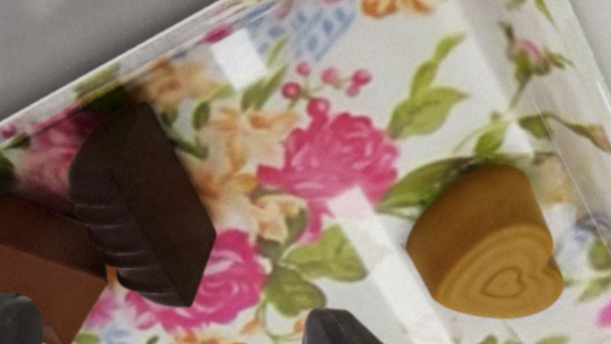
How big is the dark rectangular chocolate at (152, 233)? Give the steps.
Real span ≈ 3.7 cm
Edge pixels: (95, 126), (190, 305)
Span in the image = √((190 − 95)² + (305 − 126)²) = 203 px
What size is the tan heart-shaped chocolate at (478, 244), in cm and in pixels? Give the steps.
Real span ≈ 2.8 cm
Edge pixels: (454, 181), (508, 318)
Span in the image = √((508 − 454)² + (318 − 181)²) = 147 px
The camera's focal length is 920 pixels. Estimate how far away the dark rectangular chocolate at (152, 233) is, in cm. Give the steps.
Depth = focal length × real span ÷ span in the image = 920 × 3.7 ÷ 203 = 16.8 cm
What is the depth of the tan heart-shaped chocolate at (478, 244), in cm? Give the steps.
Depth = focal length × real span ÷ span in the image = 920 × 2.8 ÷ 147 = 17.5 cm
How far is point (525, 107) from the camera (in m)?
0.179
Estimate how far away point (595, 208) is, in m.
0.190
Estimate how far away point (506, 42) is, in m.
0.172
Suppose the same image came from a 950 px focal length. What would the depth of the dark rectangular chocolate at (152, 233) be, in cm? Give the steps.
Depth = focal length × real span ÷ span in the image = 950 × 3.7 ÷ 203 = 17.3 cm
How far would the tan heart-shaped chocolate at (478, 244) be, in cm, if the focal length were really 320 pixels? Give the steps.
Depth = focal length × real span ÷ span in the image = 320 × 2.8 ÷ 147 = 6.1 cm
